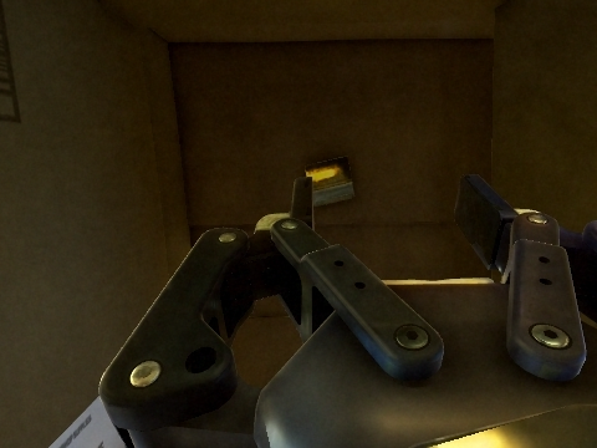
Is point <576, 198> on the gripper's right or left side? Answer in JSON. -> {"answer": "right"}
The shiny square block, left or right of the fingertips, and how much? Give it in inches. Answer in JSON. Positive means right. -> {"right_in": -0.4}
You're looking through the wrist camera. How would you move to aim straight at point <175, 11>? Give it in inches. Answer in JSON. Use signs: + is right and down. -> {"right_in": -4.8, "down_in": -2.6}
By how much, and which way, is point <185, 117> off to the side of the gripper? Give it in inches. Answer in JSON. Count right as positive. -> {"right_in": -6.0}
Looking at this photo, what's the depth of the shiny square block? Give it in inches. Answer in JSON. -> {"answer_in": 15.1}
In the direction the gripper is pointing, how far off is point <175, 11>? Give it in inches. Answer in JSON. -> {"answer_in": 6.2}
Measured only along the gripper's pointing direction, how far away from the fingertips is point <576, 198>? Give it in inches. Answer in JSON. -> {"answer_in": 2.5}
